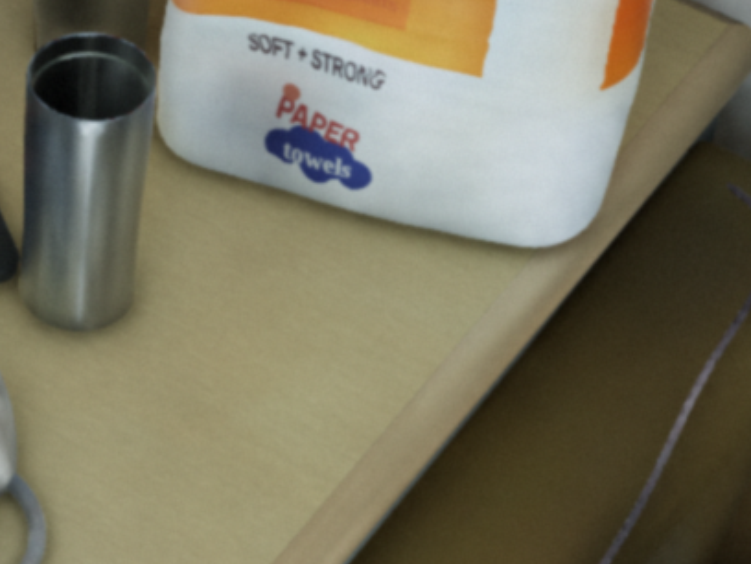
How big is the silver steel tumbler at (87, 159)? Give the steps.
Actual span ≈ 19.6 cm
Opposite edges: (79, 331), (93, 33)
Span in pixels = sqrt((93 - 79)^2 + (331 - 33)^2) = 298 px
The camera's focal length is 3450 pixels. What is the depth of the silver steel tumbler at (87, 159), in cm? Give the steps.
Distance = focal length * actual span / span in pixels = 3450 * 19.6 / 298 = 226.9 cm
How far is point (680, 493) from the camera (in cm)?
223.7
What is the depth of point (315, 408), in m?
2.16
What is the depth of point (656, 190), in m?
2.41
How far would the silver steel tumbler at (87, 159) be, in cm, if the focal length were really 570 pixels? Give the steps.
Distance = focal length * actual span / span in pixels = 570 * 19.6 / 298 = 37.5 cm
